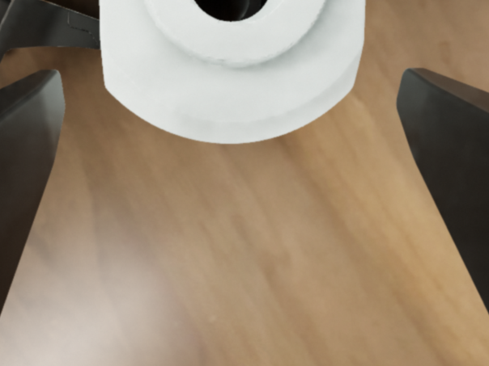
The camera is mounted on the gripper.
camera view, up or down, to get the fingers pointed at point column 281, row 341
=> Down
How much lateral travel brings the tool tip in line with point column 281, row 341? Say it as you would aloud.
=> Right thirty-two millimetres
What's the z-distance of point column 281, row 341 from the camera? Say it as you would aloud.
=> Two hundred forty-six millimetres
